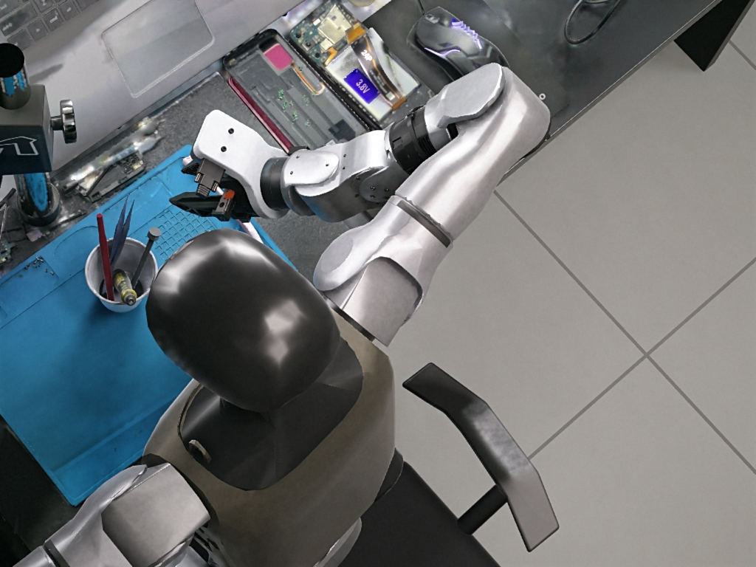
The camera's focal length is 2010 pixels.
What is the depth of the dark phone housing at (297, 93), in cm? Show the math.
Actual size: about 7.2 cm
Edges: (270, 119), (318, 74)
Apparent size = sqrt((318 - 270)^2 + (119 - 74)^2) = 66 px
Distance = focal length * actual size / apparent size = 2010 * 7.2 / 66 = 219.3 cm
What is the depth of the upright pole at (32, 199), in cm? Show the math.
Actual size: about 4.3 cm
Edges: (16, 201), (59, 197)
Apparent size = sqrt((59 - 16)^2 + (201 - 197)^2) = 43 px
Distance = focal length * actual size / apparent size = 2010 * 4.3 / 43 = 201.0 cm
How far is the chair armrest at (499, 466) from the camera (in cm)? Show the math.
Actual size: about 23.9 cm
Edges: (423, 367), (551, 535)
Apparent size = sqrt((551 - 423)^2 + (535 - 367)^2) = 211 px
Distance = focal length * actual size / apparent size = 2010 * 23.9 / 211 = 227.7 cm
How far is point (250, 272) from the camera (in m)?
1.46
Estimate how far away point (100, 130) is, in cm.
205.5
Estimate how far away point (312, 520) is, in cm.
172.4
